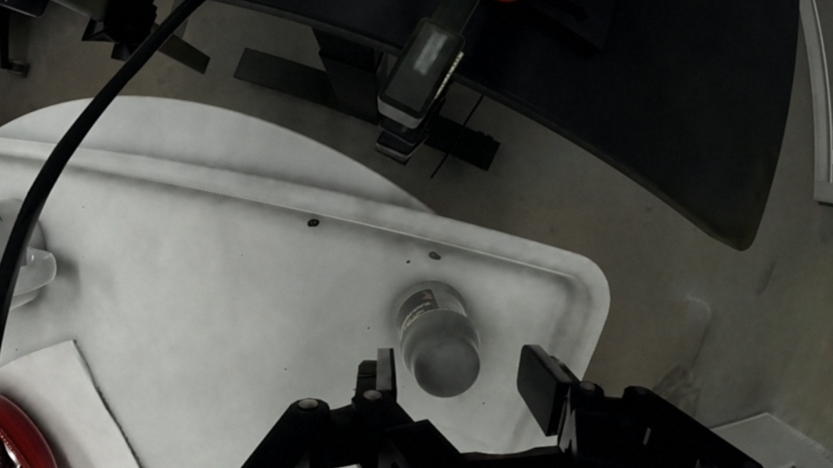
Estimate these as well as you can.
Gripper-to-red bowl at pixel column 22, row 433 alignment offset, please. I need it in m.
Left: 0.321 metres; down: 0.101 metres.
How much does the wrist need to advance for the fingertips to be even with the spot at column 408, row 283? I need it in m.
0.071 metres.
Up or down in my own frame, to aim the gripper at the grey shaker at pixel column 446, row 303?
Up.
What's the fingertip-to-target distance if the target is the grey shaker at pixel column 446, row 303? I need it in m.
0.043 metres.
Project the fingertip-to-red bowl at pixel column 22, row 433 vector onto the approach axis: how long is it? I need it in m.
0.039 metres.
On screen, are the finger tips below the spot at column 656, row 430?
No.
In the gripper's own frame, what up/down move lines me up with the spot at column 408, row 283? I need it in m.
Up: 0.018 metres.
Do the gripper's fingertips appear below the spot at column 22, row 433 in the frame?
No.
